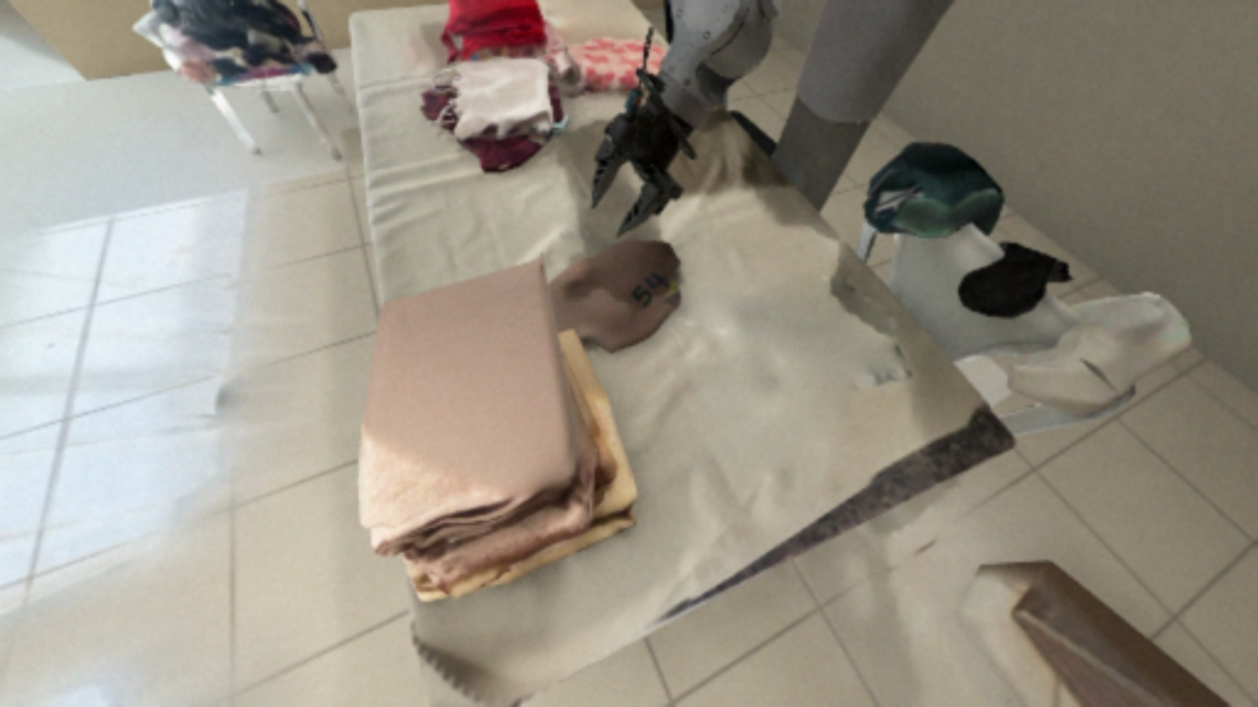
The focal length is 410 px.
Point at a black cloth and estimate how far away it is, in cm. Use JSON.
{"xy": [1013, 285], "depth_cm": 47.6}
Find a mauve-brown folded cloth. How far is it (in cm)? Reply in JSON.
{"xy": [458, 443], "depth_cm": 29.9}
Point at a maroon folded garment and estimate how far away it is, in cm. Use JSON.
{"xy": [495, 160], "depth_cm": 77.1}
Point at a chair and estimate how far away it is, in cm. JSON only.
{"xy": [296, 89], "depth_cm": 166.8}
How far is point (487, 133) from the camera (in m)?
0.794
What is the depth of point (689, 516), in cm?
48.0
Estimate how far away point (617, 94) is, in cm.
95.0
